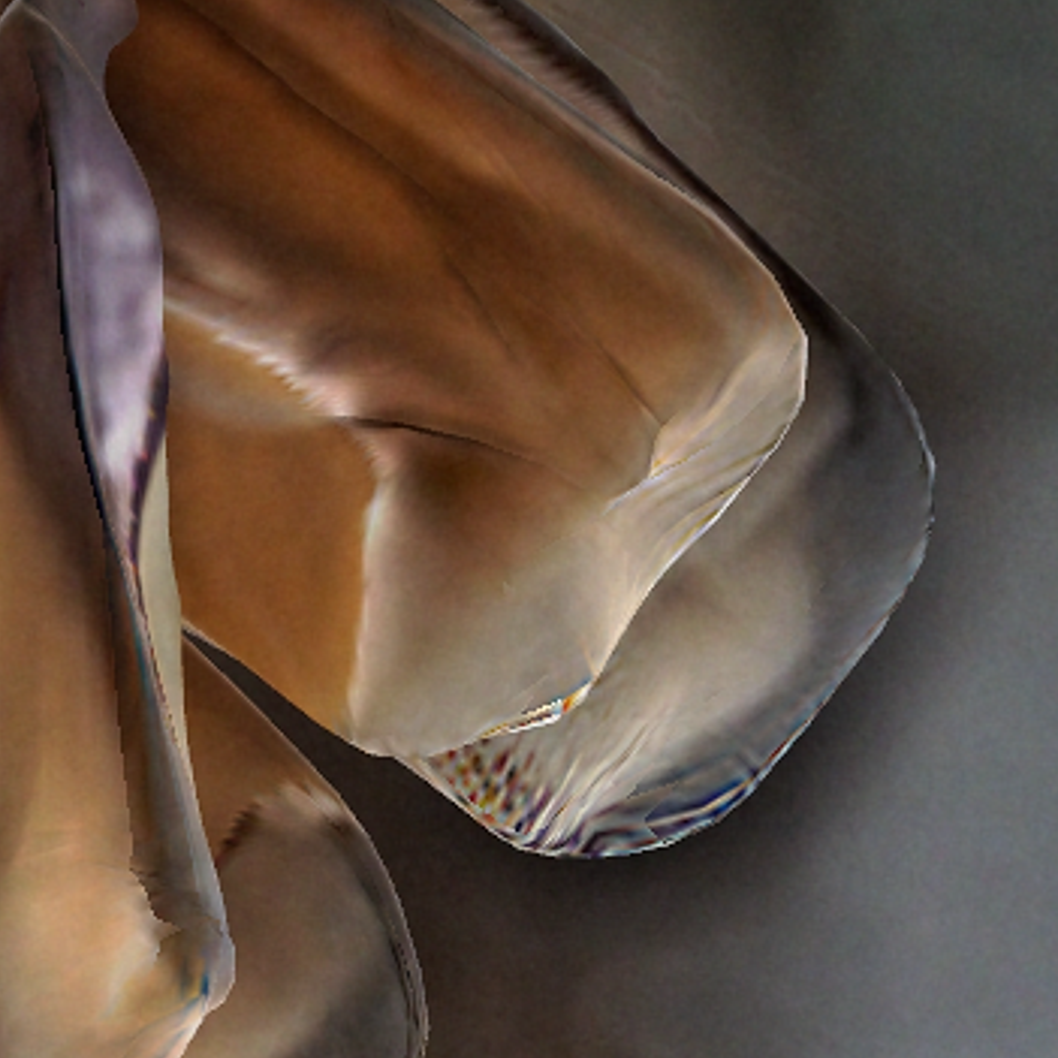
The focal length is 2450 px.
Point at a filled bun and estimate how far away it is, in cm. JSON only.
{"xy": [420, 275], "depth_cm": 20.3}
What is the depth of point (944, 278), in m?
0.288
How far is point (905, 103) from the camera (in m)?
0.293
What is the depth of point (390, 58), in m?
0.206
